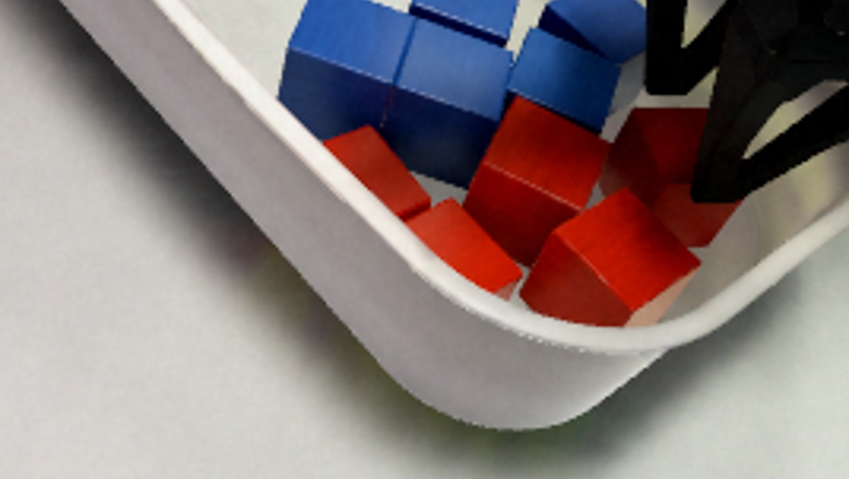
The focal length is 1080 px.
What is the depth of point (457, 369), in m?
0.264
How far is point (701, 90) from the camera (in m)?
0.361
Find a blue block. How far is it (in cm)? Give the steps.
Location: (346, 74)
Endpoints: (285, 49), (393, 85)
Size in the image = sqrt((393 - 285)^2 + (85 - 49)^2) = 114 px
True size ≈ 3.2 cm
Distance from the camera = focal length * true size / size in the image = 1080 * 3.2 / 114 = 30.3 cm
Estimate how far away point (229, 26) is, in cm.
34.1
